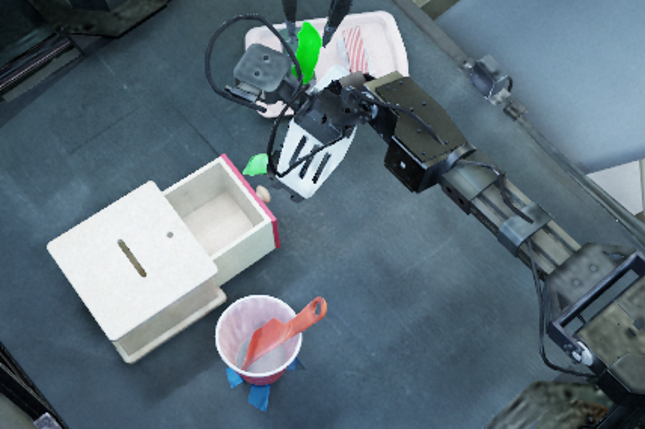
Q1. what length is the white box @ (166, 274)
(Unit: metres) Round it.
A1. About 0.3 meters.

Q2. Which is at less depth: the white box @ (166, 274) or the red block @ (354, 41)?
A2. Looks like the white box.

Q3. Can you estimate how wide the white box @ (166, 274) actually is (metres)? Round it.
A3. Something like 0.2 meters.

